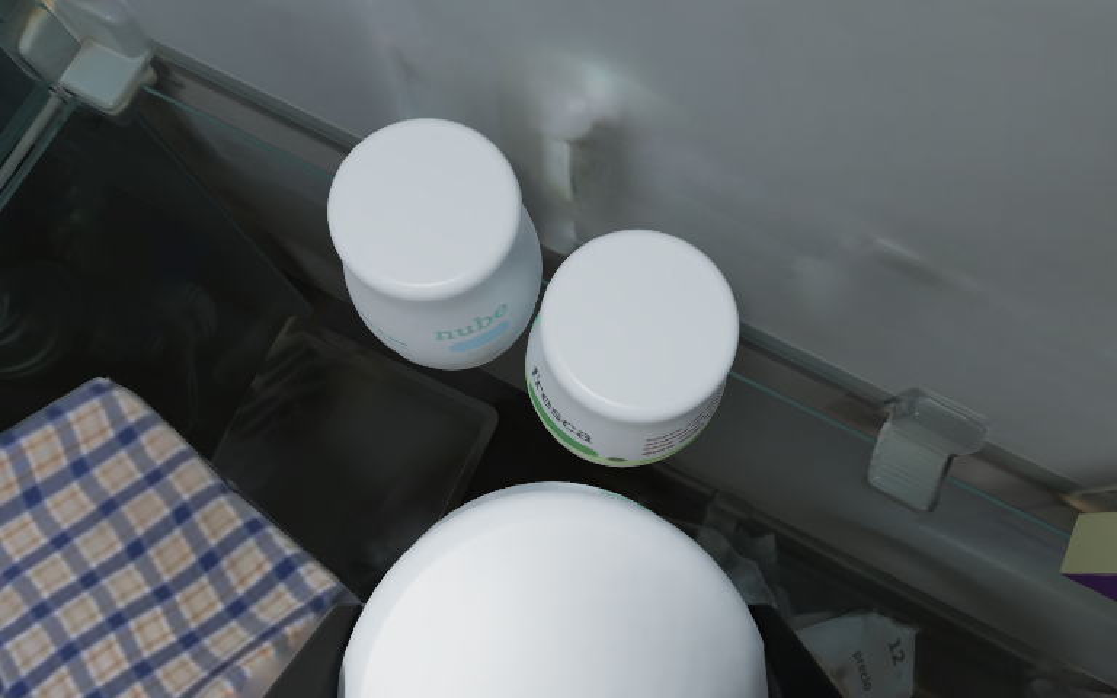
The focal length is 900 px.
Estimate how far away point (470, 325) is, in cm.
22.9
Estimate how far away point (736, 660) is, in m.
0.092
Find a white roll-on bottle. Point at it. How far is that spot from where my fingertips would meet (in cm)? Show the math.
Where the fingertips would meet: pixel (553, 635), depth ≈ 10.7 cm
White roll-on bottle: pixel (636, 375), depth ≈ 20.1 cm
Ahead = object depth − fingertip depth = 20.1 − 10.7 = 9.4 cm
Right of the fingertips ≈ 1.8 cm
Down from the fingertips ≈ -2.8 cm
Distance = √(ahead² + right² + down²) = √(9.4² + 1.8² + (-2.8)²) = 10.0 cm
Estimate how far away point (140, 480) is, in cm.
26.7
